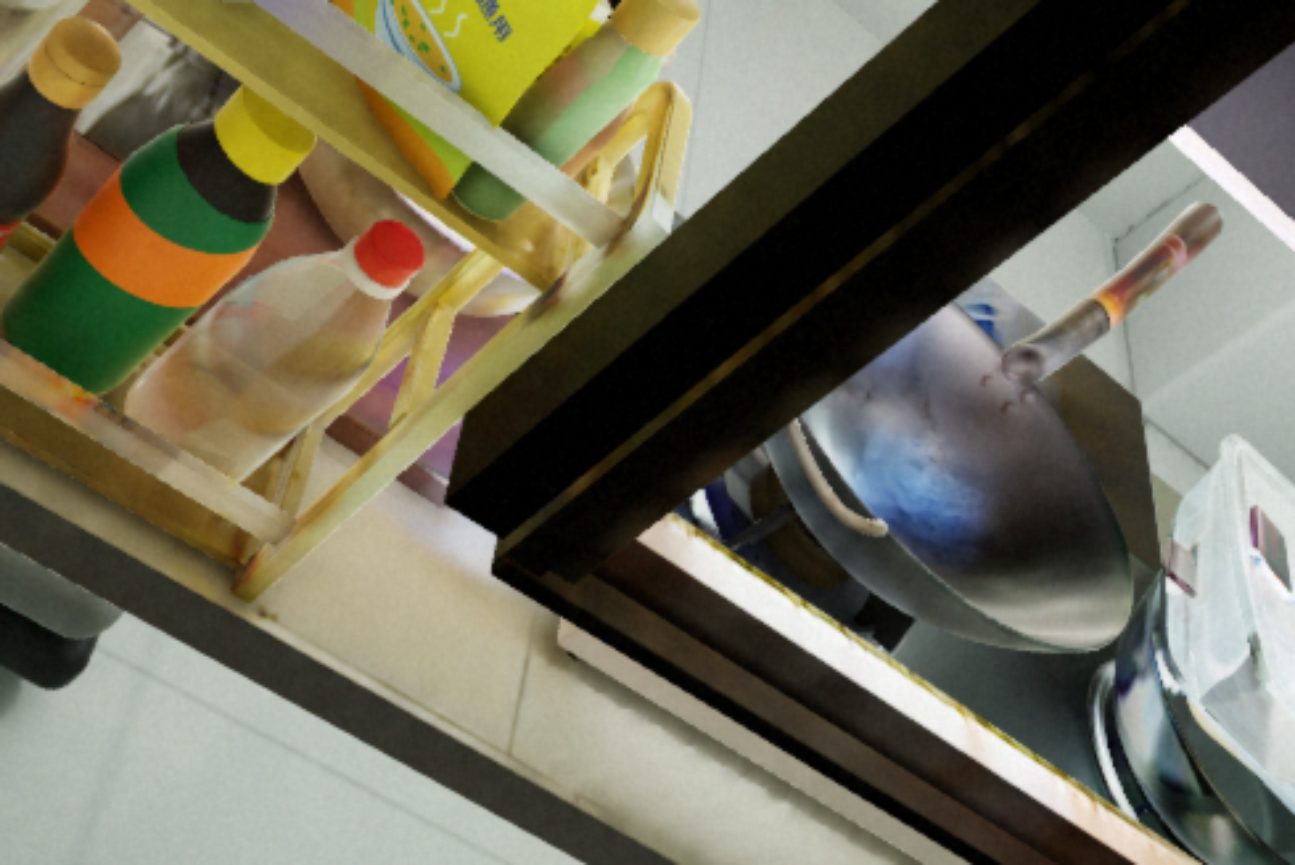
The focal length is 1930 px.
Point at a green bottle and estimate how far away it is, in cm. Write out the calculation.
Pixel: (191, 199)
Edges: (84, 206), (192, 314)
Span in pixels = sqrt((192 - 84)^2 + (314 - 206)^2) = 153 px
Real span: about 7.8 cm
Depth = focal length * real span / span in pixels = 1930 * 7.8 / 153 = 98.4 cm
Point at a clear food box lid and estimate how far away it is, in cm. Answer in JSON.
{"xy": [1293, 599], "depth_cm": 134.6}
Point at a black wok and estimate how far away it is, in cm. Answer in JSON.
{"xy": [926, 490], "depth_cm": 138.8}
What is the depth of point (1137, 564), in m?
1.70
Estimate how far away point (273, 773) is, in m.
2.03
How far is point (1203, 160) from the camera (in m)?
0.93
